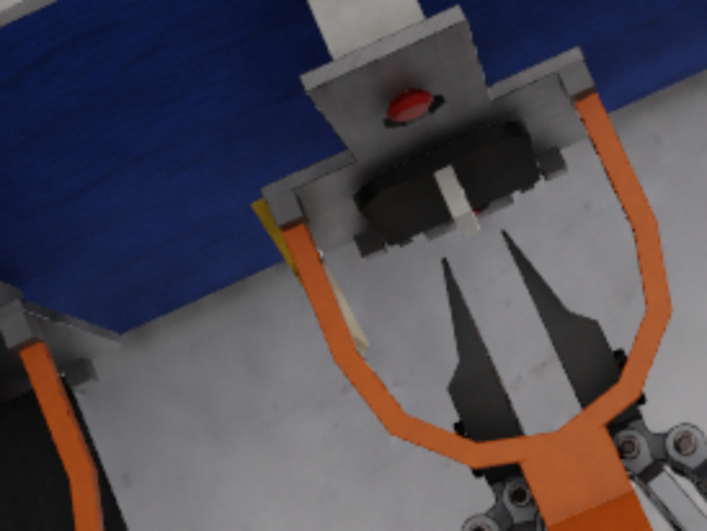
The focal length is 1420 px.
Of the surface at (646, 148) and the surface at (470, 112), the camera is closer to the surface at (470, 112).
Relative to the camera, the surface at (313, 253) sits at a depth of 34.8 cm.
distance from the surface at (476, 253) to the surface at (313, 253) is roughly 21.7 cm
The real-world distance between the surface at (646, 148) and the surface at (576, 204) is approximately 3.5 cm.
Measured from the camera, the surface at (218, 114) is 38.8 cm away.
